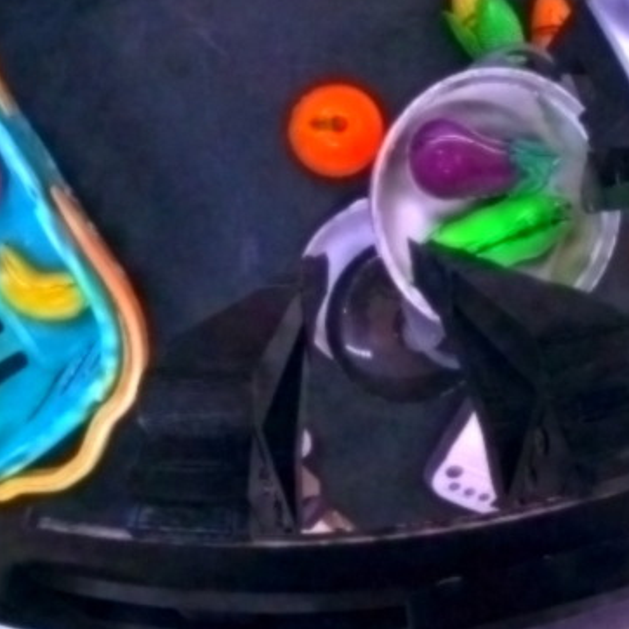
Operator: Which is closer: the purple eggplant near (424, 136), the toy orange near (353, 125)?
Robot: The purple eggplant.
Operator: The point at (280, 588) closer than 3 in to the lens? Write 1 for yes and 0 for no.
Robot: 1
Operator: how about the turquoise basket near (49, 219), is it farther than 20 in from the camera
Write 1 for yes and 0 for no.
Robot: 0
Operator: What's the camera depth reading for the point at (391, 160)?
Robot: 9.3 in.
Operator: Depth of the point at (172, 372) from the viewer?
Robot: 3.1 in.
